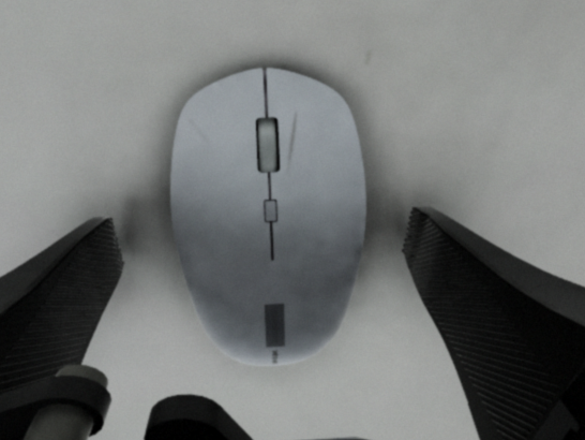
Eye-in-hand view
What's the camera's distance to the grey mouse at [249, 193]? 10 centimetres
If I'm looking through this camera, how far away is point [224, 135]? 10 centimetres
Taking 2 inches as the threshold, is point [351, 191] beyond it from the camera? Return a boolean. True
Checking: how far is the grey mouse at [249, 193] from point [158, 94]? 5 centimetres
